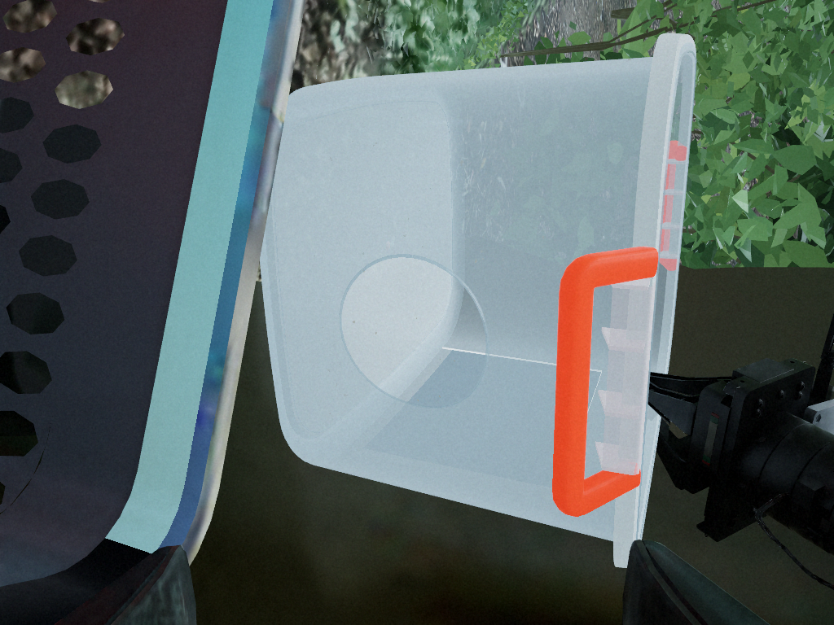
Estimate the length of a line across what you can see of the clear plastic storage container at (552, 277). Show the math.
Real size ≈ 18.5 cm
Opposite edges: (448, 499), (487, 68)
Apparent size = sqrt((487 - 448)^2 + (499 - 68)^2) = 433 px
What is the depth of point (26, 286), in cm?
25.7
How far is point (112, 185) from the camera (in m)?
0.253
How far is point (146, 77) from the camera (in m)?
0.257
